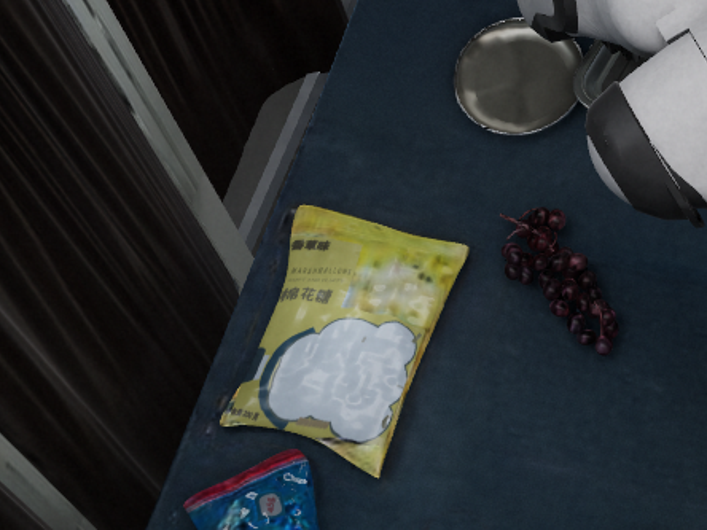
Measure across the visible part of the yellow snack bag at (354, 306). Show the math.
True span ~ 22.6 cm
Endpoints: (308, 437), (384, 226)
Apparent span = sqrt((384 - 308)**2 + (437 - 226)**2) = 224 px
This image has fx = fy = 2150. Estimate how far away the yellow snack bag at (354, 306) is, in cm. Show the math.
Depth = focal length * true span / apparent span = 2150 * 22.6 / 224 = 216.9 cm
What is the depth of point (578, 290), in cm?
209.1
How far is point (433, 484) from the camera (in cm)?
205.8
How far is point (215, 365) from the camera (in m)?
2.162
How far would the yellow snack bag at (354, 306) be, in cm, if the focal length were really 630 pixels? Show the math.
Depth = focal length * true span / apparent span = 630 * 22.6 / 224 = 63.6 cm
